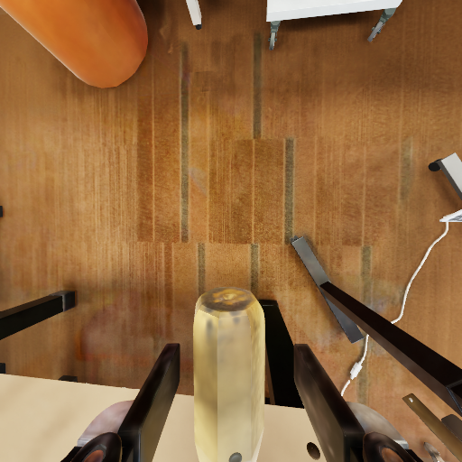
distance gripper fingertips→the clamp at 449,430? 14.4 inches.
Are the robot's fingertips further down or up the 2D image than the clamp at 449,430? Up.
